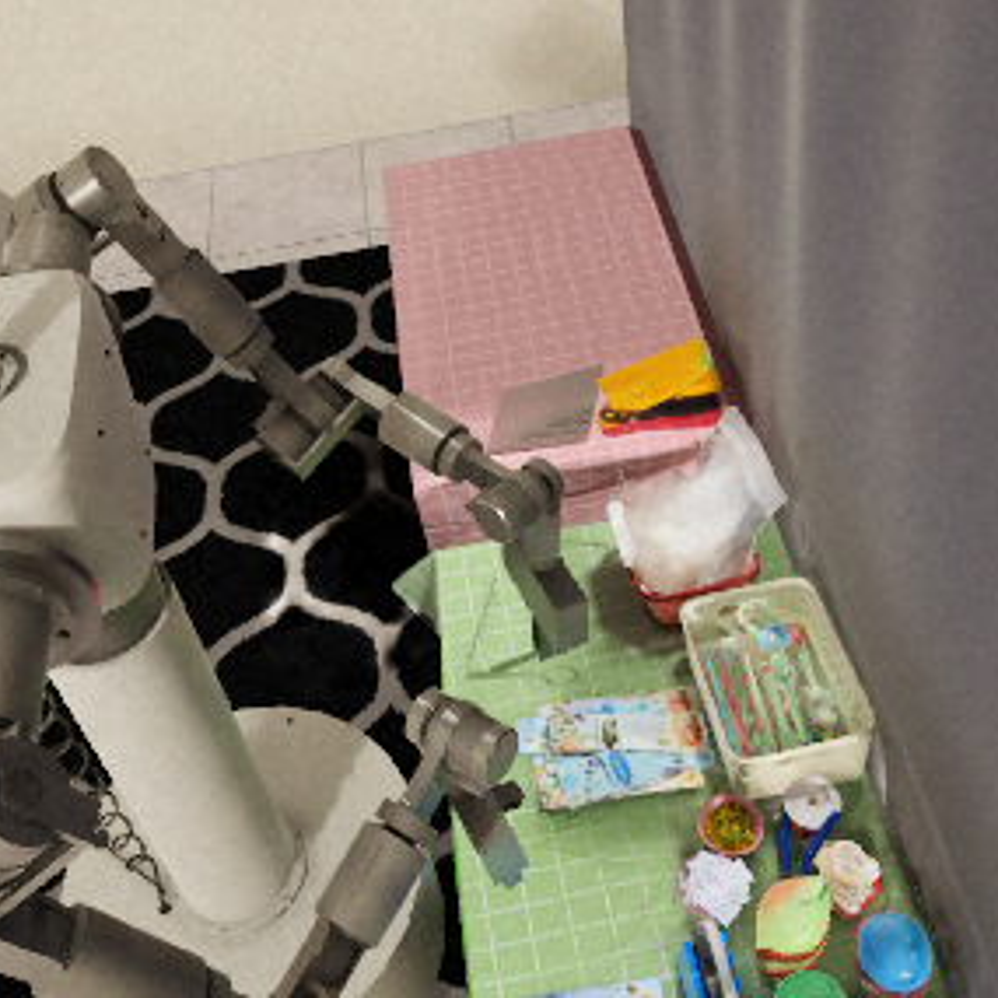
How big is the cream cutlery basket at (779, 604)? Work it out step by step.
True size ≈ 26.4 cm
Edge pixels: (748, 585), (812, 776)
Size in the image = √((812 − 748)² + (776 − 585)²) = 201 px
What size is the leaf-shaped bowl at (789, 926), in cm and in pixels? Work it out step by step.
True size ≈ 8.3 cm
Edge pixels: (756, 913), (829, 913)
Size in the image = 829 − 756 = 73 px
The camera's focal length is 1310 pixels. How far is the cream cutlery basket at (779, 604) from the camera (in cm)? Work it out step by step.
Distance from the camera = focal length × true size ÷ size in the image = 1310 × 26.4 ÷ 201 = 172.1 cm
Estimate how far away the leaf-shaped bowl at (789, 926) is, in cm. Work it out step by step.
Distance from the camera = focal length × true size ÷ size in the image = 1310 × 8.3 ÷ 73 = 148.9 cm
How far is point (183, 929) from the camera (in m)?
1.765
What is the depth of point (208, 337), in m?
1.601
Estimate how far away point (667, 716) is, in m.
1.778
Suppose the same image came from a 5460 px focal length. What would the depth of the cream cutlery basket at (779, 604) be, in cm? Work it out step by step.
Distance from the camera = focal length × true size ÷ size in the image = 5460 × 26.4 ÷ 201 = 717.1 cm
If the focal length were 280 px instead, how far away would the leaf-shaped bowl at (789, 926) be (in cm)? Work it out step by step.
Distance from the camera = focal length × true size ÷ size in the image = 280 × 8.3 ÷ 73 = 31.8 cm
